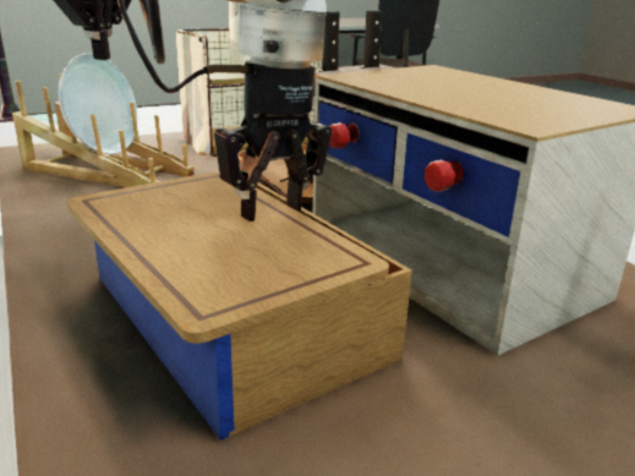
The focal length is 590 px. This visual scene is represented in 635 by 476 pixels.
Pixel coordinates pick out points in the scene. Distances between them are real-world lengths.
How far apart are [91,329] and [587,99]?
644 millimetres

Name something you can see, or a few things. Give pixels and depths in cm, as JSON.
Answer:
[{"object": "knob", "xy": [341, 130], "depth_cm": 75.0}, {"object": "cabinet", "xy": [492, 258], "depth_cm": 81.5}, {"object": "wooden plate rack", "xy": [155, 159], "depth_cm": 113.9}]

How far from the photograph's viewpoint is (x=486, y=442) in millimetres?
522

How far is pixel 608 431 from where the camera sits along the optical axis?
538 millimetres

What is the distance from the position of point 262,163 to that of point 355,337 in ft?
0.69

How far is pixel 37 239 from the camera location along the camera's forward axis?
86.2 cm

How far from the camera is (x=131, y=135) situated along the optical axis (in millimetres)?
1154

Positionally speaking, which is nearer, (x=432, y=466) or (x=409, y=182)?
(x=432, y=466)

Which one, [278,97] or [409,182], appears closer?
[278,97]

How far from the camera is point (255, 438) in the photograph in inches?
20.42

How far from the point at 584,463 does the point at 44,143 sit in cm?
123.3

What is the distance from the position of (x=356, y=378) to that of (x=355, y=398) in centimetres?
2.8

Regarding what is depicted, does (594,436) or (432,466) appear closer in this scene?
(432,466)

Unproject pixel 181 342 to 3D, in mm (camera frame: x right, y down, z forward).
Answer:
(-126, 96, 543)

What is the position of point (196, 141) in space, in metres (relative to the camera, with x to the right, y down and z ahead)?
(-0.265, -0.211, 1.283)

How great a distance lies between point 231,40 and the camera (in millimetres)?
1282

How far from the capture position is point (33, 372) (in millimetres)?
590

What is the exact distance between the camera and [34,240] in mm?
859
